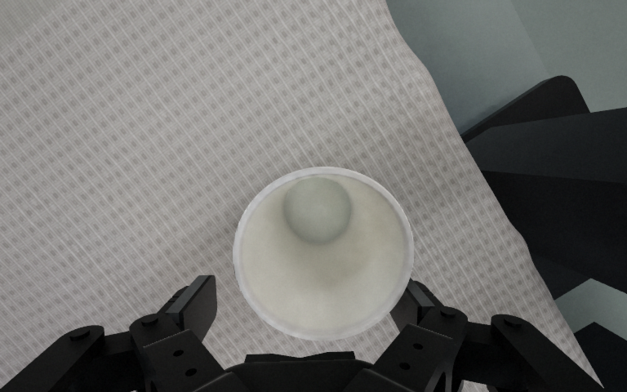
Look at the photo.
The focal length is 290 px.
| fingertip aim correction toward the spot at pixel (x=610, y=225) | Right by 11 inches, up by 0 inches. |
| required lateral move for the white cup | Right. |
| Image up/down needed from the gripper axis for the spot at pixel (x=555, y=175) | Up. |
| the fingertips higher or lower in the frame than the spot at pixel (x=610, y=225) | Lower. |
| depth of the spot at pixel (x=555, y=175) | 11 inches. |
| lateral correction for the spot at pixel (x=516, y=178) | Right by 10 inches. |
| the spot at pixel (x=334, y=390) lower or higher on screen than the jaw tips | Lower. |
